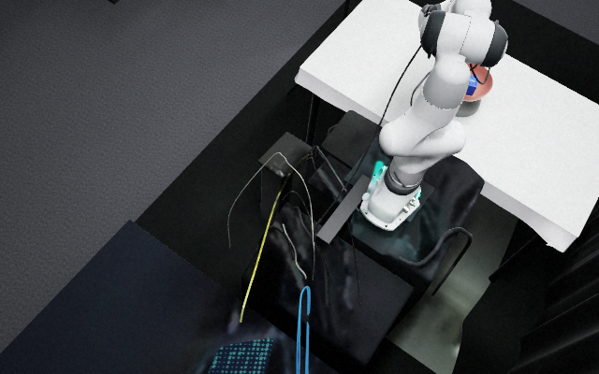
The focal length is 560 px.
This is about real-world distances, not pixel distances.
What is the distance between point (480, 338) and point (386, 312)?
0.943 meters

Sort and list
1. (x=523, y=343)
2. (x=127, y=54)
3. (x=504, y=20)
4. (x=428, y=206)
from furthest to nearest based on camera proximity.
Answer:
(x=504, y=20)
(x=127, y=54)
(x=523, y=343)
(x=428, y=206)

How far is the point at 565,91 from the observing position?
2.297 m

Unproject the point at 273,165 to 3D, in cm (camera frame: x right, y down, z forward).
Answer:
(-10.4, -8.9, 227.6)

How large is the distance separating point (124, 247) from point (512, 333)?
5.798 feet

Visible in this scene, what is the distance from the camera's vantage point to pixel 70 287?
1.825 metres

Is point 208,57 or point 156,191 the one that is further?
point 208,57

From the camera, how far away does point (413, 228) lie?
6.249 feet

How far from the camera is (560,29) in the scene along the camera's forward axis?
3478 millimetres

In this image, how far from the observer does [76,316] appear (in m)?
1.784

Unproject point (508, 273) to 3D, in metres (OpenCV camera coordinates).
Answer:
(1.008, 0.417, 2.710)

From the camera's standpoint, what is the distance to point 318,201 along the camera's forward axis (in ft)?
6.783

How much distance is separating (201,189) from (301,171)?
63.4 cm

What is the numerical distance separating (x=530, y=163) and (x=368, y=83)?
68.9cm

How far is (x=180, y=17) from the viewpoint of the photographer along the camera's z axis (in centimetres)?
332.0

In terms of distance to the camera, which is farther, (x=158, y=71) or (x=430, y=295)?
(x=158, y=71)

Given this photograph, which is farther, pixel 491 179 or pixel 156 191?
pixel 156 191

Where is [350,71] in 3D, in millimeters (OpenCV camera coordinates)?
(206, -466, 2269)

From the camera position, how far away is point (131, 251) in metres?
1.896

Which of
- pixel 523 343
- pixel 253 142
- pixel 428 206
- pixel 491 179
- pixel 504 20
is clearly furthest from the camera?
pixel 504 20

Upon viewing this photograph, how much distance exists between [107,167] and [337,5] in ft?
5.553

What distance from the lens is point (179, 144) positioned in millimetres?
2920

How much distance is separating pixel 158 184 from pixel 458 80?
70.92 inches
